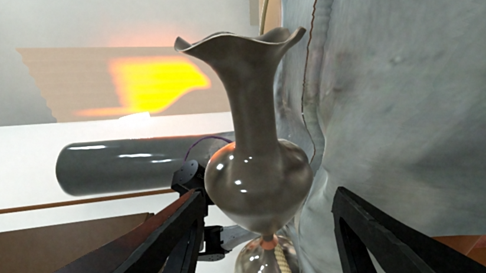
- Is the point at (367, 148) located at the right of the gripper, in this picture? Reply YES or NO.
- YES.
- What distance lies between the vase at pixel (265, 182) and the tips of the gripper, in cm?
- ~3.6 centimeters.
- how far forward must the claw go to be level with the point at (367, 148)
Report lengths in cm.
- ~0.5 centimeters.
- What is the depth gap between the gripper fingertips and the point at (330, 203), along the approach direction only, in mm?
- ~14 millimeters.
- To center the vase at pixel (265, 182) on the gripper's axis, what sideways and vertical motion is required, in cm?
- 0.2 centimeters to the left / 1.8 centimeters down.
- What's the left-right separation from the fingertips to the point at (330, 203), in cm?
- 3.6 centimeters to the right.
